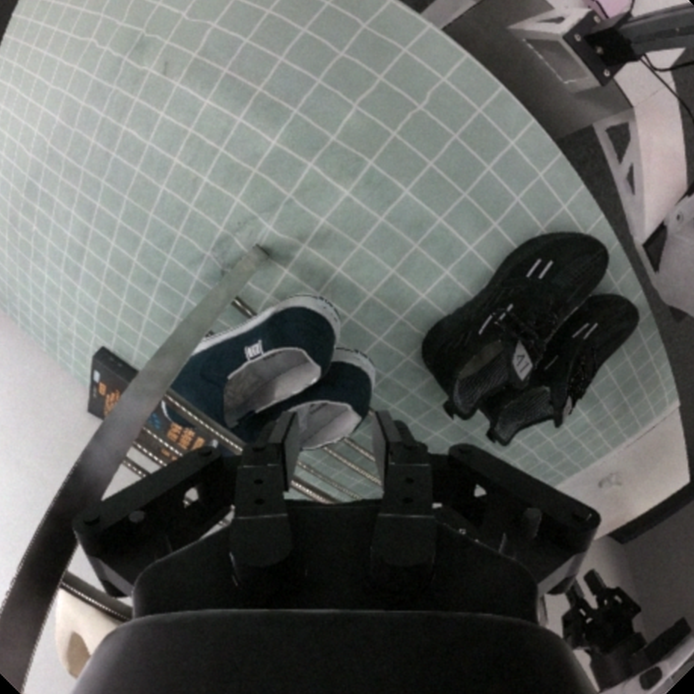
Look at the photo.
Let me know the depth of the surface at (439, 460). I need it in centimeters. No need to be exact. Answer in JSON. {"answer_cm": 11}
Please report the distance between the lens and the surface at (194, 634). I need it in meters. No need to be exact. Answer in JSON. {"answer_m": 0.02}
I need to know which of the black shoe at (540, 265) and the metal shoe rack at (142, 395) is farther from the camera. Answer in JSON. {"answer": "black shoe"}
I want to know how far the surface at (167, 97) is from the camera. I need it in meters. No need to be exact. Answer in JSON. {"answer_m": 0.26}
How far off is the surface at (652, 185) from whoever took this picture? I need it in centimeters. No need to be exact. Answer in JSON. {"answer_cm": 28}
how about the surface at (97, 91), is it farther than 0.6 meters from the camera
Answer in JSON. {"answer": false}
